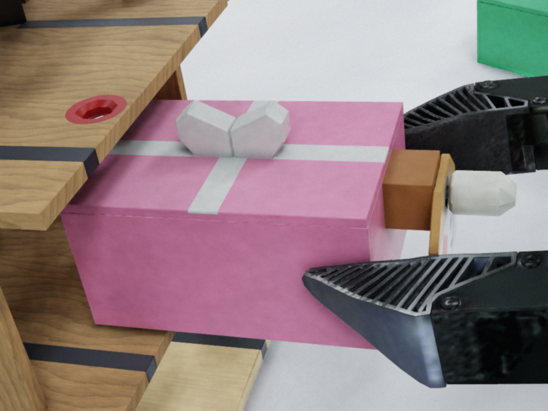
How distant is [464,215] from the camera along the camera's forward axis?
503 millimetres

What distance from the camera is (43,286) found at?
1.129 feet

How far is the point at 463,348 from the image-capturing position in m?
0.233

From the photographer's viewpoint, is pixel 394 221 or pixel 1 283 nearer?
pixel 394 221

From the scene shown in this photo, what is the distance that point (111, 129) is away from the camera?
0.869ft

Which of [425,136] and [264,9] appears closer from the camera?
[425,136]

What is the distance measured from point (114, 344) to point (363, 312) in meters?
0.104

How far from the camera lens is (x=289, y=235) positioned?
26.6cm

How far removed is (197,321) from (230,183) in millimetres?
52

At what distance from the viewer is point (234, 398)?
39.4cm

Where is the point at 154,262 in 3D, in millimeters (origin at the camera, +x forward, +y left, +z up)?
(288, 40, -19)

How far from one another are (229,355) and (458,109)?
17.0cm

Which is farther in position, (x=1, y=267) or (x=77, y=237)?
(x=1, y=267)

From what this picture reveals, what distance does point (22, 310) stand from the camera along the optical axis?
33.3 centimetres

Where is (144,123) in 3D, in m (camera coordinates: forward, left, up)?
(0.325, 0.049, 0.031)

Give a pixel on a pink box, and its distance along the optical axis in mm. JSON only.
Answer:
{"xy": [197, 149], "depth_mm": 297}

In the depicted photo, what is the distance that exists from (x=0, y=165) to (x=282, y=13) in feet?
1.927

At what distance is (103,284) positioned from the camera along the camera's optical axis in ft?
0.987
